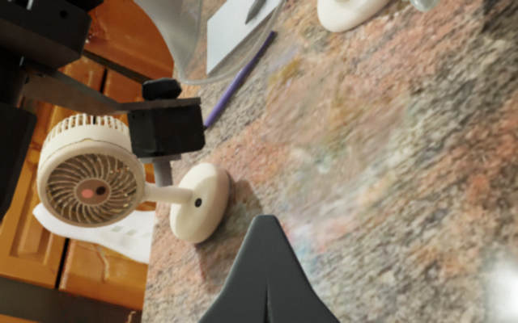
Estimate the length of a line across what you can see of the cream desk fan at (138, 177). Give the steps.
True size ≈ 16.6 cm
Endpoints: (38, 163), (229, 190)
Size in pixels = √((229 - 38)² + (190 - 163)²) = 193 px
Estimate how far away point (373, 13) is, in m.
0.43
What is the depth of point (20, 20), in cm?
15.5
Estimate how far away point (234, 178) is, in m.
0.51
